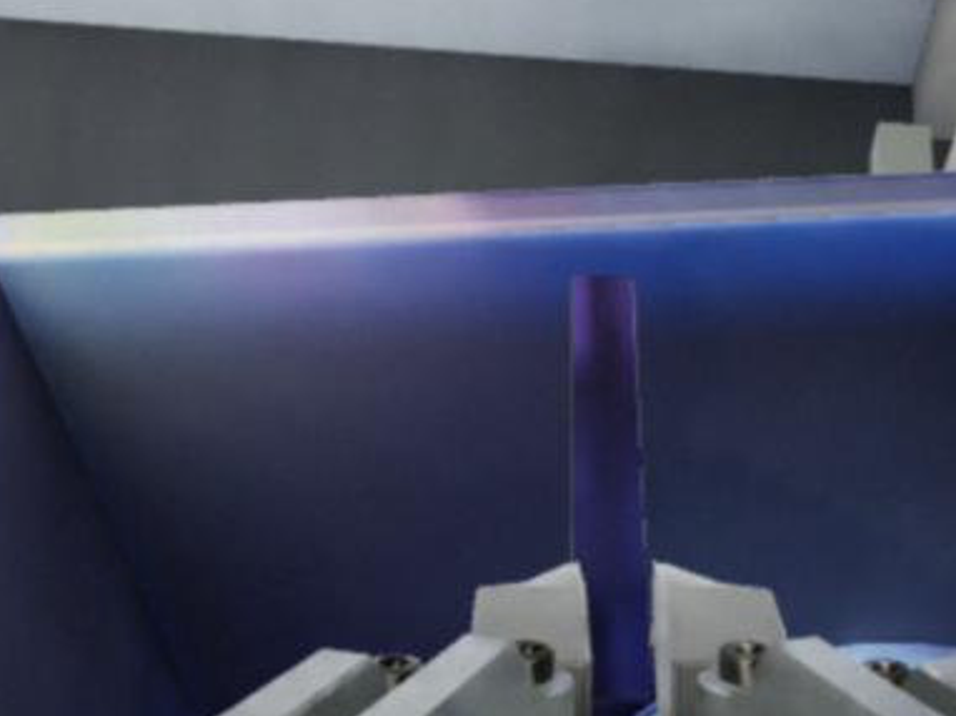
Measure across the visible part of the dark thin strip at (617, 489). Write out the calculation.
Actual size ~ 1.0 cm
Edges: (571, 491), (643, 488)
Size in pixels = sqrt((643 - 571)**2 + (491 - 488)**2) = 72 px
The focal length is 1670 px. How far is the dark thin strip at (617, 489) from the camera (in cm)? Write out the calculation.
Distance from the camera = focal length * actual size / size in pixels = 1670 * 1.0 / 72 = 23.2 cm
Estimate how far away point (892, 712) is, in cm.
13.5
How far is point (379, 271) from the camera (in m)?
0.371
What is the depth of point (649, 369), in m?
0.411
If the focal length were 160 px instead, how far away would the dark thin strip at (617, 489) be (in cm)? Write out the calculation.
Distance from the camera = focal length * actual size / size in pixels = 160 * 1.0 / 72 = 2.2 cm
